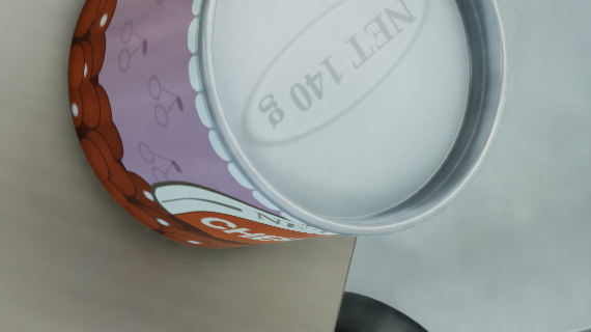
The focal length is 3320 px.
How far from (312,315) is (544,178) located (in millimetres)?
899

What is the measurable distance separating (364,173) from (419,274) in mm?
901

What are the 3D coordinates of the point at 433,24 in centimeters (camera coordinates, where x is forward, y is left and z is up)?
(62.4, -2.6, 2.7)

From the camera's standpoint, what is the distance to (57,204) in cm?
63.4

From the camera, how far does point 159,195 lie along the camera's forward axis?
62.5cm

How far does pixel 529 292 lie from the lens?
154.2 cm

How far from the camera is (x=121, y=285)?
0.640m

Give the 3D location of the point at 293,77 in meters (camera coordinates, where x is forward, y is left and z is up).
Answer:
(0.607, 0.000, 0.016)

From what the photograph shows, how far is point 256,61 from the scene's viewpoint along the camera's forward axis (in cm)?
60.3

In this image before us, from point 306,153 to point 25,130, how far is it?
0.059m

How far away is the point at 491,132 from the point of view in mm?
618

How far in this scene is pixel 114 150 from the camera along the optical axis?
626 millimetres

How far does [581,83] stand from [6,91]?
957 mm

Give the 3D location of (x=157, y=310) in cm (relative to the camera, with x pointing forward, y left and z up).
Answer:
(64.3, 2.7, -2.8)

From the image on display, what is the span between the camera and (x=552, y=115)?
1.558 meters

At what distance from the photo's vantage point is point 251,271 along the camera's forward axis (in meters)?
0.654

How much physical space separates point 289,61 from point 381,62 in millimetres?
20
